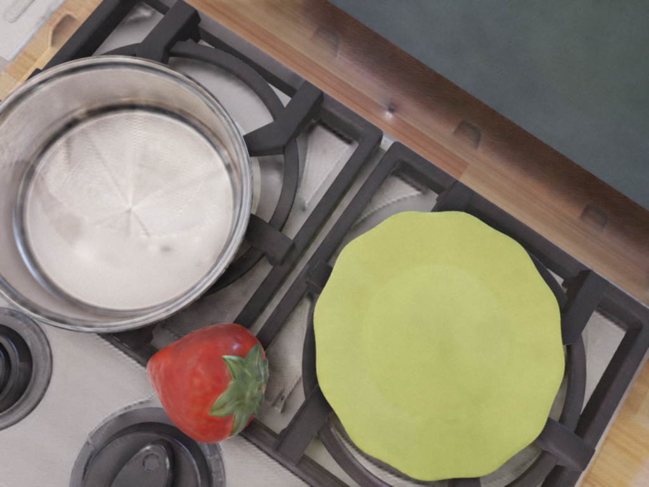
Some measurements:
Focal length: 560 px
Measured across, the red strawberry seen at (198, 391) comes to 3.8 centimeters.
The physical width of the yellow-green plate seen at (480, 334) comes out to 9.5 centimeters.
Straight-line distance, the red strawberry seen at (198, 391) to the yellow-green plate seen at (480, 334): 10.7 centimeters.
